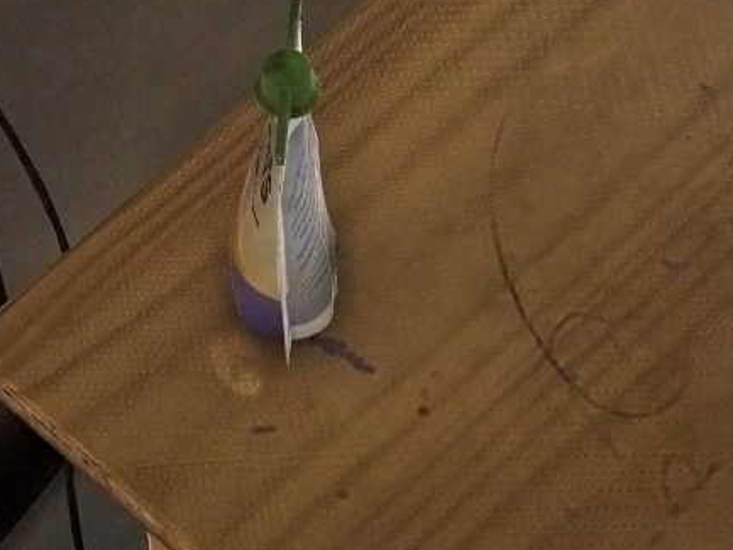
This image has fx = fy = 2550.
Which is closer to where the photo was taken from, the food pouch @ [288, 273] or point [215, 60]?
A: point [215, 60] B: the food pouch @ [288, 273]
-> B: the food pouch @ [288, 273]
Range to point [197, 112]?
A: 117.2 cm B: 205.9 cm
-> B: 205.9 cm
Could you estimate how far point [451, 93] is from the camera?
A: 93.2 cm B: 132.6 cm
-> A: 93.2 cm
Give the depth of point [649, 82] relative to the camera.
A: 93.4 cm B: 48.4 cm
-> A: 93.4 cm
Tell me how far into the scene point [710, 505] sits, measured from the camera.
A: 154.1 cm B: 84.6 cm
-> B: 84.6 cm
I'd like the distance from the camera to point [479, 398].
A: 86.8 cm B: 26.3 cm C: 47.7 cm D: 14.4 cm
-> A: 86.8 cm
Kindly provide the distance between point [649, 82] and the food pouch @ [288, 273].
A: 6.5 cm B: 10.8 cm C: 3.8 cm D: 18.2 cm
-> D: 18.2 cm
